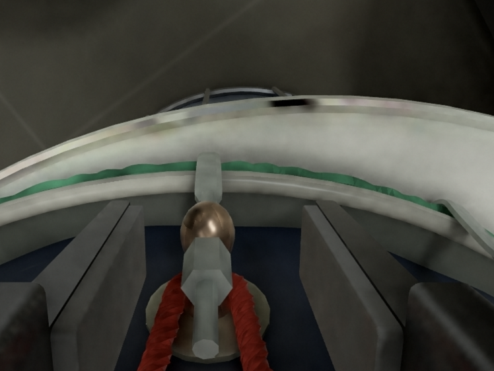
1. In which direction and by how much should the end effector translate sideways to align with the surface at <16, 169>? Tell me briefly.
The side-to-side move that centers the gripper on the surface at <16, 169> is 3.0 inches left.
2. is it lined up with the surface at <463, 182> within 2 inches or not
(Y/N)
N
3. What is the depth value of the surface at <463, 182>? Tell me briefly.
Measured from the camera, the surface at <463, 182> is 6.5 inches away.
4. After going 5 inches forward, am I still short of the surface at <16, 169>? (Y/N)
N
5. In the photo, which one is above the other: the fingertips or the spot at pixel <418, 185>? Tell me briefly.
The spot at pixel <418, 185> appears above the fingertips in the photo.
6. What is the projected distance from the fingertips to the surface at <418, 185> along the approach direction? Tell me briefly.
Looking down the gripper's axis, the fingertips are behind the surface at <418, 185> by 2.6 inches.
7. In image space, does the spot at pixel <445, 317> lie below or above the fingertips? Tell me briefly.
In the picture, the spot at pixel <445, 317> is below the fingertips.
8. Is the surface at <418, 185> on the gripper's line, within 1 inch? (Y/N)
N
